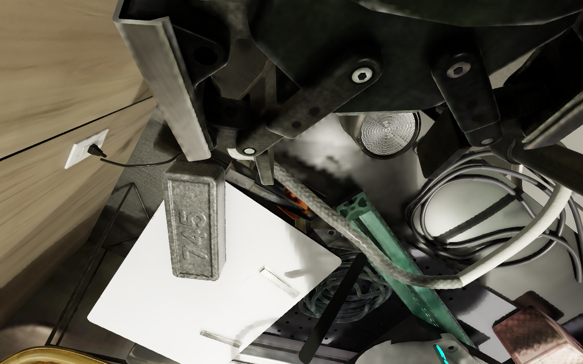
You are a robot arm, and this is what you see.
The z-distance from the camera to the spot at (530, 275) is 16.1 in.
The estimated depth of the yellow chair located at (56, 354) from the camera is 27.4 in.
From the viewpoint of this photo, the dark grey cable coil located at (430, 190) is 13.0 in away.
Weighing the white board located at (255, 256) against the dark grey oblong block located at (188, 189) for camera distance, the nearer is the dark grey oblong block.
